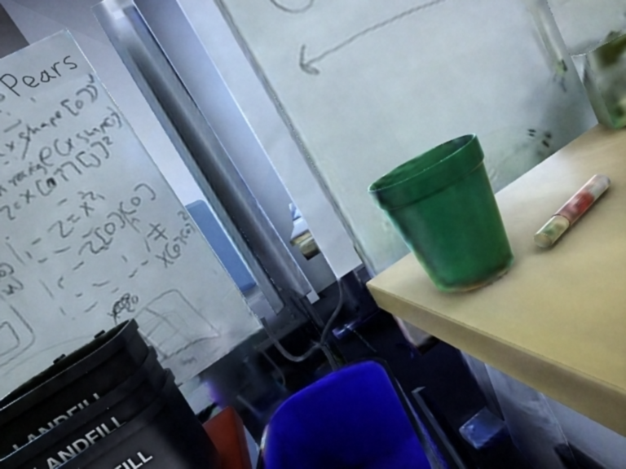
Prompt: Tell me how far it is between the green cup at (436, 186) and point (562, 235). (Unit: meters)
Response: 0.099

Prompt: Calculate the distance from point (590, 376) to the black bin at (68, 395). (Unit: meters)
Response: 0.492

Prompt: Say whether the pen at (597, 187) sits closer to the lens than the black bin at (68, 395) does.
Response: Yes

Prompt: How far back from the lens is the green cup at (436, 186), in meters?
Response: 0.210

Prompt: What's the camera-distance offset of point (613, 133) beyond point (562, 235), in meters?
Response: 0.118

Prompt: Tell which is farther away: point (429, 255) or point (598, 288).
Response: point (429, 255)

Prompt: Point (451, 349) vs point (469, 246): is the first one nearer the camera?
Response: No

Prompt: depth from camera for point (590, 376)
(Unit: meters)
Response: 0.138

